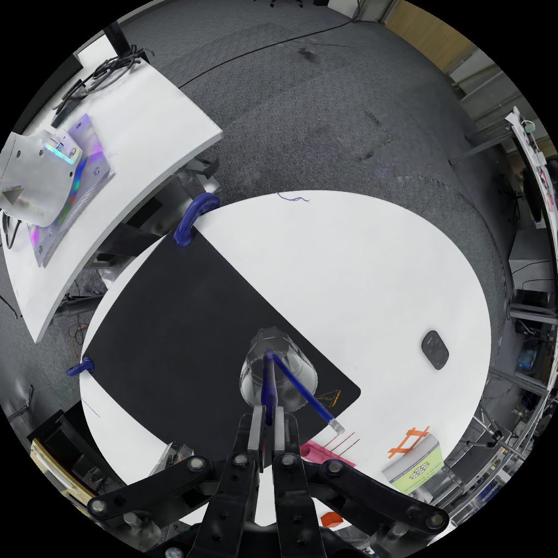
The axial distance from the jaws to the pinkish-red tube at (313, 451) is 18.0 centimetres.
Aligning the claw with the dark blue curved tube at (183, 233) in the tool frame takes 12.7 centimetres to the left and 13.2 centimetres up.
The black rounded bar at (431, 351) lies roughly 40.2 centimetres from the fingertips.
Projected onto the approach axis, the distance from the fingertips to the blue pen at (282, 367) comes to 13.1 centimetres.
Looking through the camera, the dark blue curved tube at (183, 233) is about 26.8 centimetres away.
